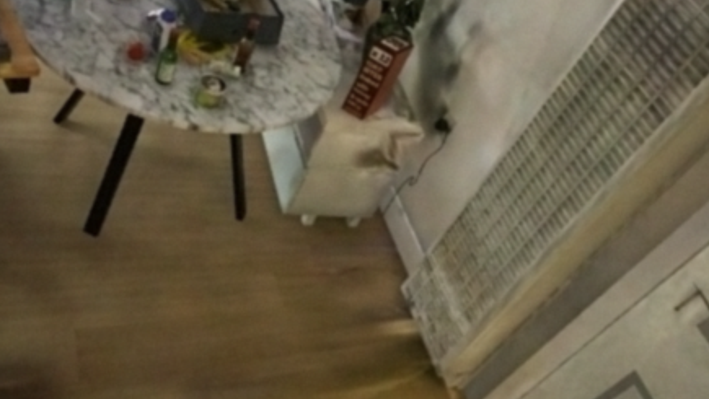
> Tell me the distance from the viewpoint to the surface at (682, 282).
1.69 m.
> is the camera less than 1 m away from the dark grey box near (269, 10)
No.
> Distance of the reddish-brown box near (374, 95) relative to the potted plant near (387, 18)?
0.27 m.
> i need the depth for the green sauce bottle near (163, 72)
1.82 m.
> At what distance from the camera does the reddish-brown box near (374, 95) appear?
2.27 m.
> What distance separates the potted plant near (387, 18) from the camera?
2.26 m.
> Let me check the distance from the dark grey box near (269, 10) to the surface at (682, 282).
1.52 m.
